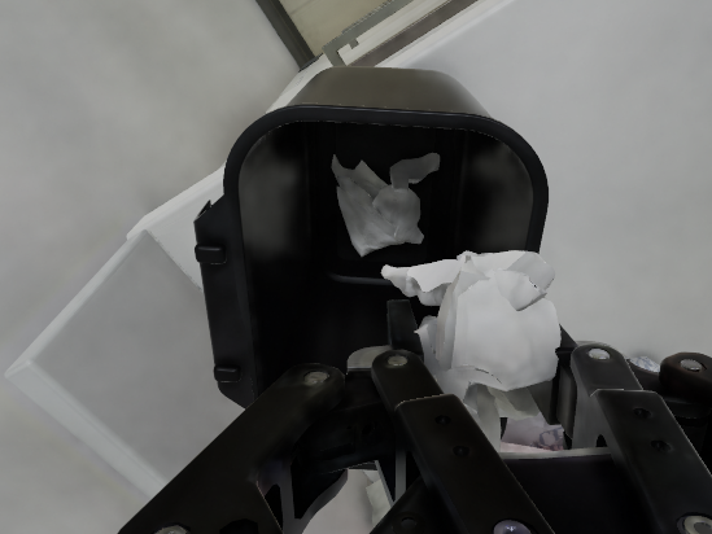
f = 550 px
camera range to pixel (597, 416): 0.10 metres
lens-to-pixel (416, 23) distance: 0.44 metres
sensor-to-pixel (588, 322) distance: 0.43 metres
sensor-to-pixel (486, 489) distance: 0.08 metres
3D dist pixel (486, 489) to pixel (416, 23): 0.42 metres
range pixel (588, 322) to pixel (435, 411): 0.38 metres
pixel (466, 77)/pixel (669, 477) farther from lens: pixel (466, 77)
